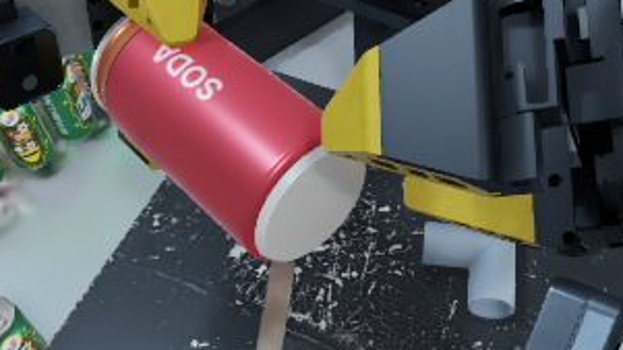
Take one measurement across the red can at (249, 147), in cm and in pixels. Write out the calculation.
Actual size: about 14.3 cm
Edge pixels: (117, 22), (336, 229)
Size in the image = sqrt((336 - 117)^2 + (229 - 22)^2) = 301 px
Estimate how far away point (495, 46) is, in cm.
22.7
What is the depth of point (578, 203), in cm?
27.1
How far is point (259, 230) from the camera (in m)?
0.31
